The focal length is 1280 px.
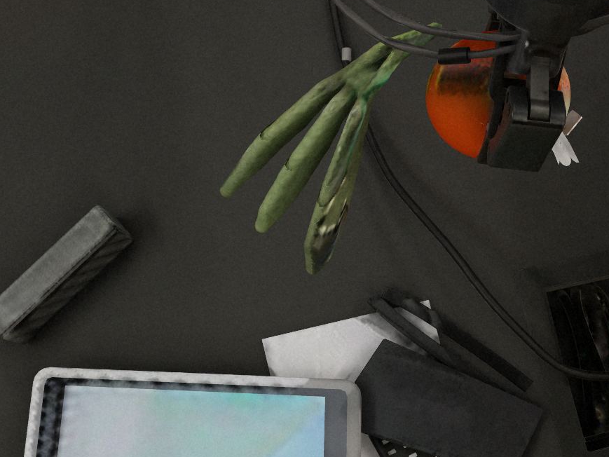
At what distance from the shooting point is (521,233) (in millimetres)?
1037

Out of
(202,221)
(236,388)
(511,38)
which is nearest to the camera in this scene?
(511,38)

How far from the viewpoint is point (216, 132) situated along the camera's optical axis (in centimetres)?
108.3

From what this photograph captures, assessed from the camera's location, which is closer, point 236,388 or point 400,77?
point 236,388

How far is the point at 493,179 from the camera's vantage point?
1.047 metres

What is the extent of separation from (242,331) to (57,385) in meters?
0.155

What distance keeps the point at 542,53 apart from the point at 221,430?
0.469m

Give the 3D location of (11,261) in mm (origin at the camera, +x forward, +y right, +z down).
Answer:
(1085, -248, 28)

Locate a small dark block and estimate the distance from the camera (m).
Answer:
[61,274], 1.020 m

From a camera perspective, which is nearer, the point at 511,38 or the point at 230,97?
the point at 511,38

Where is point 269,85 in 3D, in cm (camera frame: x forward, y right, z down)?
(108.4, -3.0, -12.1)

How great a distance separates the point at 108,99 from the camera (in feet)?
3.606

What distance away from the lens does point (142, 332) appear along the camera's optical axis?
1.061 meters

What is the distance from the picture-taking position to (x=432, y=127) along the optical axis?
1061 mm

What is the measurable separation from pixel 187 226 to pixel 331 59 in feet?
0.609

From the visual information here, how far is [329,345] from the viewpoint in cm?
103.8

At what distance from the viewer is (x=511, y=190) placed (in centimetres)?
104.4

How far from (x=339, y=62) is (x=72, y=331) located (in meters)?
0.317
